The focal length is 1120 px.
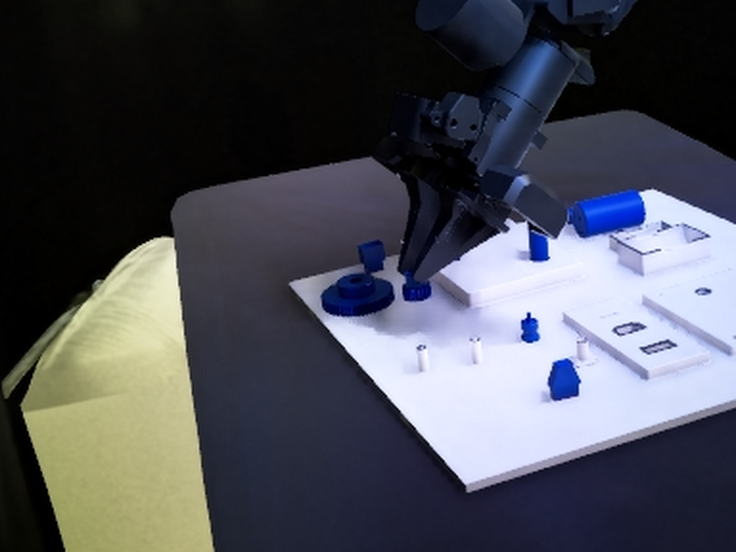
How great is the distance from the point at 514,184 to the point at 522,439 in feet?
0.579

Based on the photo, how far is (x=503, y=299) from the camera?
0.926m

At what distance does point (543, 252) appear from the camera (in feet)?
3.126

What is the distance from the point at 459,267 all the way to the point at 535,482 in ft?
1.019

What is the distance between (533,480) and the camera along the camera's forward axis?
69.0 cm

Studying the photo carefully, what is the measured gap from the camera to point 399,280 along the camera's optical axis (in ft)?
3.257

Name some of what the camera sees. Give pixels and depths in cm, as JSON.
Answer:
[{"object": "large blue cylinder", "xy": [616, 206], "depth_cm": 101.7}]

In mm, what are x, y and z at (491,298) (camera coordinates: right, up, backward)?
(101, -18, -922)

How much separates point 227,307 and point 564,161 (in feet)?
1.520

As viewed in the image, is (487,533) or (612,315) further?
(612,315)

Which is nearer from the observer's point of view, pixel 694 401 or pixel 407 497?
pixel 407 497

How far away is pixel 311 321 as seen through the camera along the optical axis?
952 millimetres

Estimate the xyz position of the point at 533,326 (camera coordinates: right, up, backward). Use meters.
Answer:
(0.124, -0.038, -0.843)

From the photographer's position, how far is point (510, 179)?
2.563 ft

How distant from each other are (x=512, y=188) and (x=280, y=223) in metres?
0.463

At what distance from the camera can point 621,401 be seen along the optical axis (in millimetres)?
751

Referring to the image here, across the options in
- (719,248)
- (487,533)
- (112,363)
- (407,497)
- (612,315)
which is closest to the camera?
(487,533)

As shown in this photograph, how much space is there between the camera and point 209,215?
1255 mm
